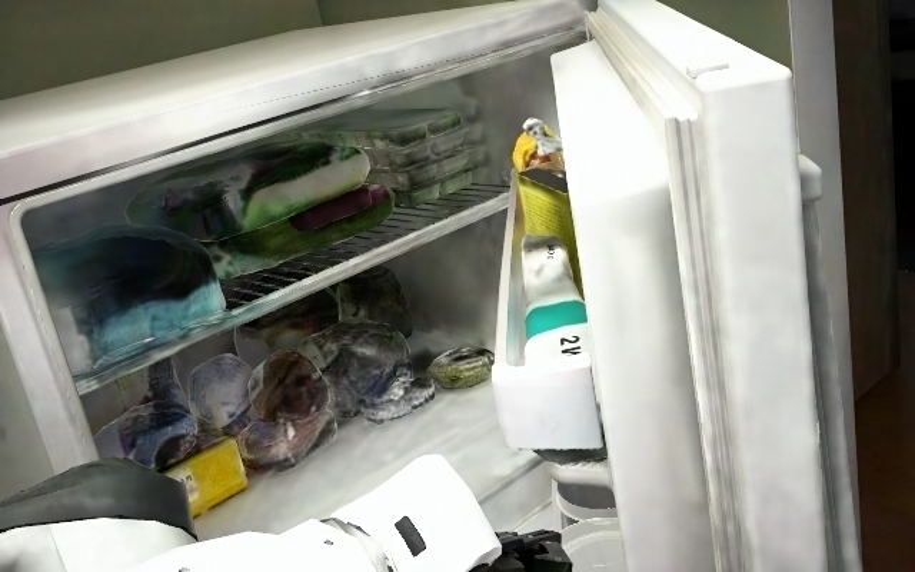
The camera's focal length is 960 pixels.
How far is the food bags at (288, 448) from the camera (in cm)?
122.4
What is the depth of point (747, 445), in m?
0.469
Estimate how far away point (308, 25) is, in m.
1.742
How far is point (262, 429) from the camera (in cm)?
125.3
